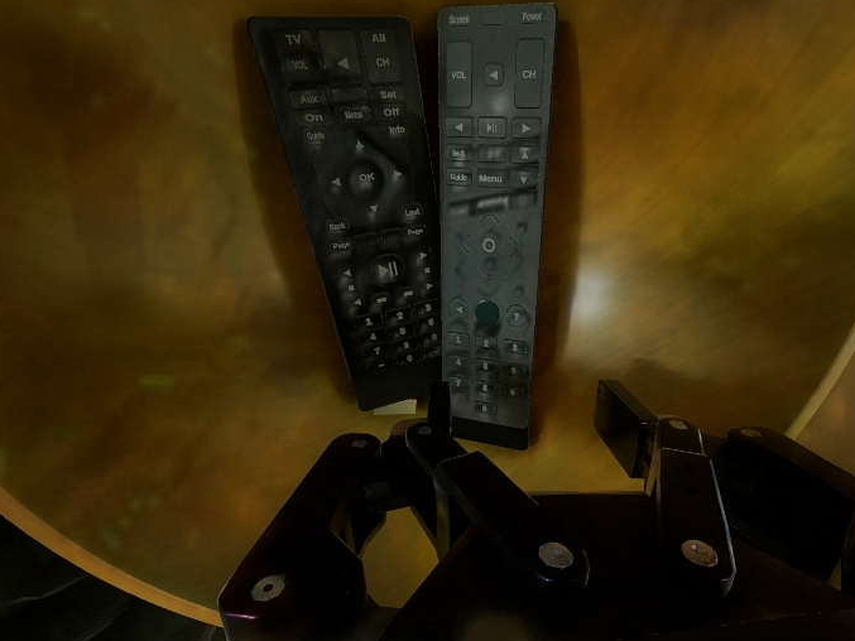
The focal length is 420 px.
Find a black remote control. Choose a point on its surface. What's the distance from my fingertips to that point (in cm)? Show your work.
Where the fingertips would meet: at (522, 398), depth: about 17.3 cm
Black remote control: at (481, 346), depth: about 20.1 cm
Ahead = object depth - fingertip depth = 20.1 - 17.3 = 2.8 cm
Right of the fingertips: about -1.5 cm
Down from the fingertips: about -2.3 cm
Straight-line distance = sqrt(ahead^2 + right^2 + down^2) = sqrt(2.8^2 + (-1.5)^2 + (-2.3)^2) = 3.9 cm
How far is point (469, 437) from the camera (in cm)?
22.2
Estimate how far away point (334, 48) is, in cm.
14.9
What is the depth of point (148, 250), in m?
0.16
